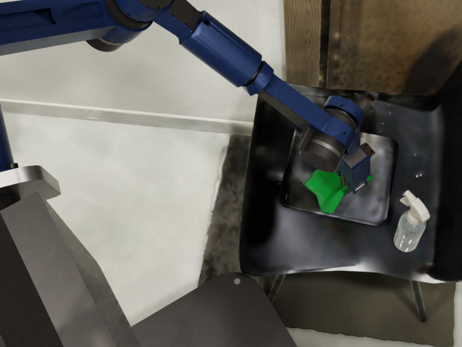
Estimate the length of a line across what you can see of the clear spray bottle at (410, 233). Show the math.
Actual size: about 4.8 cm
Opposite edges: (397, 226), (420, 238)
Apparent size = sqrt((420 - 397)^2 + (238 - 226)^2) = 26 px
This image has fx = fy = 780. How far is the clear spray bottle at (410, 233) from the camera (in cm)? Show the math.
Depth = focal length * actual size / apparent size = 780 * 4.8 / 26 = 144.0 cm
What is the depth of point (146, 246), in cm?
202.8
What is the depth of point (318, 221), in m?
1.57
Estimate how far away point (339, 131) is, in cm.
117.2
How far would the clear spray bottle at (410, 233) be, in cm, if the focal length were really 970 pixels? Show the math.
Depth = focal length * actual size / apparent size = 970 * 4.8 / 26 = 179.1 cm
